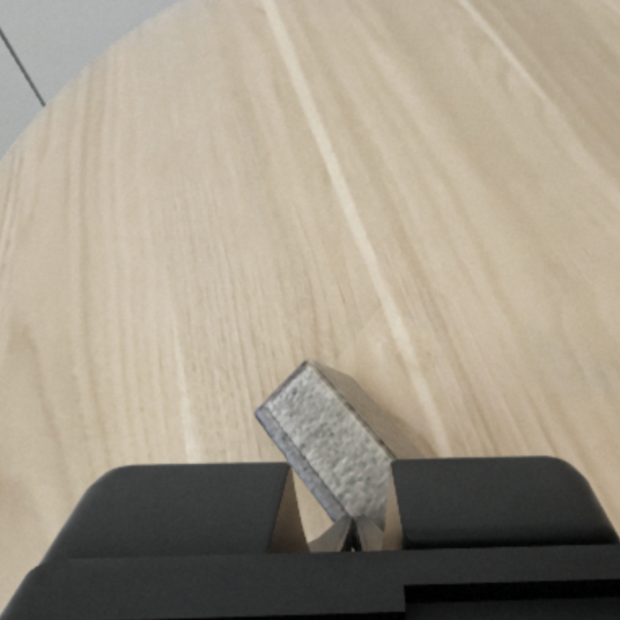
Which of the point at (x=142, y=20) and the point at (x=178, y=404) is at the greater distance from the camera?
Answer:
The point at (x=142, y=20).
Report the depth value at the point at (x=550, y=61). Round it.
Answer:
37 centimetres.
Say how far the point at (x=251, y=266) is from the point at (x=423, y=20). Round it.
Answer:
30 centimetres.
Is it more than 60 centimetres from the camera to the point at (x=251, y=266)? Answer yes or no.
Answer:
No.
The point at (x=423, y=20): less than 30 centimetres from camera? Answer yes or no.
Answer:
No.
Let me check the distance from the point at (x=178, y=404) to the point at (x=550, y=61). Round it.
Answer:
38 centimetres.
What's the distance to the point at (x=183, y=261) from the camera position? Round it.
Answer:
28 centimetres.
